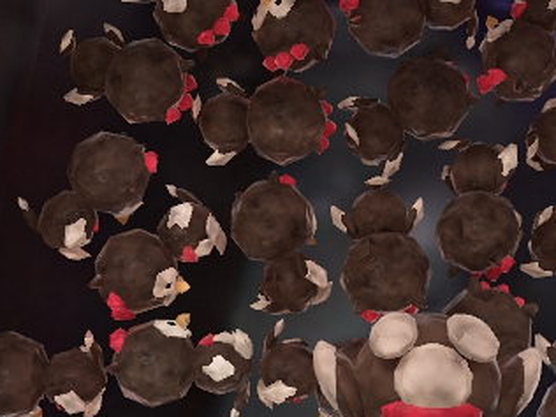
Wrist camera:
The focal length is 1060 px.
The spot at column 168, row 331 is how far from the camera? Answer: ~10.6 inches
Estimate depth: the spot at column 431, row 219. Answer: ~11.6 inches
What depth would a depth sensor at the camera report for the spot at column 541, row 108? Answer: ~11.9 inches
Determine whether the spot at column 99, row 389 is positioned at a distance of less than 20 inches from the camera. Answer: yep
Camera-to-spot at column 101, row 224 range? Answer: ~11.7 inches
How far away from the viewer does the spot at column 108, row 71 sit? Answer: ~11.3 inches
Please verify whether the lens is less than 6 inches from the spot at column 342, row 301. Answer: nope
